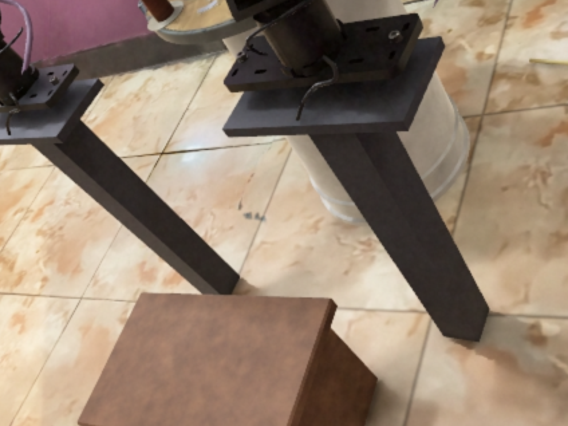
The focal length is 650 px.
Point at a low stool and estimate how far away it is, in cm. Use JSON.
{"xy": [281, 411], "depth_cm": 74.2}
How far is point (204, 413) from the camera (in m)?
0.792
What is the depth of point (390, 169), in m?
0.684
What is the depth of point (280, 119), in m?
0.623
